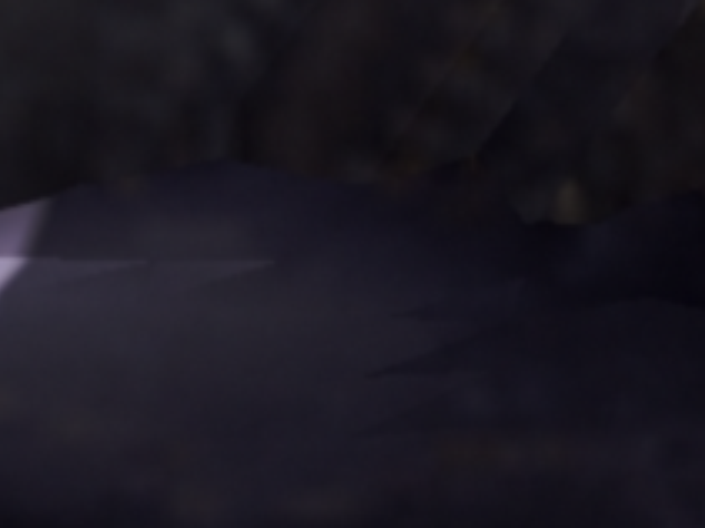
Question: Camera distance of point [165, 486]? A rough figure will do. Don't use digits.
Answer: Forty-seven centimetres

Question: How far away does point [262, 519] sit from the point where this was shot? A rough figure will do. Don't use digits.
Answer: Forty-six centimetres

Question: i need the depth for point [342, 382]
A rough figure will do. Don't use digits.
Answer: Forty-seven centimetres

